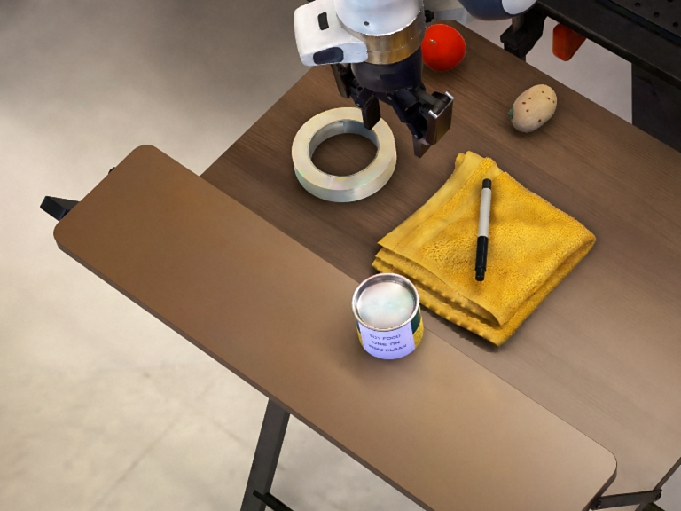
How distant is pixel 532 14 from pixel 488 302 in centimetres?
39.5

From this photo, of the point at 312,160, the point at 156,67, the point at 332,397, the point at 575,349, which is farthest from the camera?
the point at 156,67

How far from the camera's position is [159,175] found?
2.380 metres

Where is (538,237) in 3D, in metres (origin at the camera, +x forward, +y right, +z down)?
(2.410, 0.209, -0.019)

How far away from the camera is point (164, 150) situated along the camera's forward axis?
11.363 ft

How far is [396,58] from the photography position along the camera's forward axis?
2.280m

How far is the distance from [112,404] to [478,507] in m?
1.183

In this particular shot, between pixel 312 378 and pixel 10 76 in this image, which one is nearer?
pixel 312 378

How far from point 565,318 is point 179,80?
129.7 cm

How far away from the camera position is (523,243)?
241.0 cm

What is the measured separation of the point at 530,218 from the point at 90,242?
0.468 m

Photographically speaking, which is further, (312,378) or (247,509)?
(247,509)

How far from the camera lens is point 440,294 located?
2.398 meters

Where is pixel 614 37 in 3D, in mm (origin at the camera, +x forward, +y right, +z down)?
(2498, 300, -238)

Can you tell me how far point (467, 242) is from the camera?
241.4 cm

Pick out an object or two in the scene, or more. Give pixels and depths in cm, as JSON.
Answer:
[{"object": "marker", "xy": [486, 182], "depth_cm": 245.1}, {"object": "plush potato", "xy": [541, 108], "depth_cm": 249.9}, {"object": "white masking tape roll", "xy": [351, 183], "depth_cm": 247.8}]

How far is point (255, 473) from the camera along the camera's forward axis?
9.916 feet

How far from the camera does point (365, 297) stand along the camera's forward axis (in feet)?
7.254
